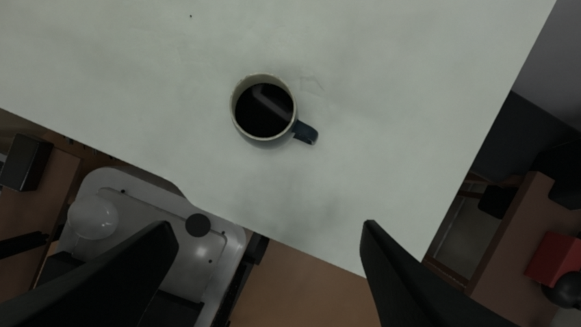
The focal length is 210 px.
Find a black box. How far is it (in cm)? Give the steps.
Position in the image: (15, 173)
Edges: (15, 190), (36, 135)
Span in pixels = √((36 - 15)² + (190 - 135)²) = 59 px
Actual span ≈ 14.1 cm
Distance from the camera = focal length · actual span / span in pixels = 210 · 14.1 / 59 = 50.2 cm
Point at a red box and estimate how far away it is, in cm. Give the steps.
Position in the image: (548, 253)
Edges: (546, 285), (572, 236)
Span in pixels = √((572 - 546)² + (285 - 236)²) = 55 px
Actual span ≈ 14.0 cm
Distance from the camera = focal length · actual span / span in pixels = 210 · 14.0 / 55 = 53.5 cm
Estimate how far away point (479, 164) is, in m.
0.637
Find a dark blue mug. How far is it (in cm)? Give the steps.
Position in the image: (260, 111)
Edges: (240, 135), (296, 100)
Span in pixels = √((296 - 240)² + (135 - 100)²) = 66 px
Actual span ≈ 8.0 cm
Distance from the camera = focal length · actual span / span in pixels = 210 · 8.0 / 66 = 25.5 cm
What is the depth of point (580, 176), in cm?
53.0
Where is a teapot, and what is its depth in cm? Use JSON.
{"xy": [568, 290], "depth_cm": 51.7}
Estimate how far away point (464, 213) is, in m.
1.062
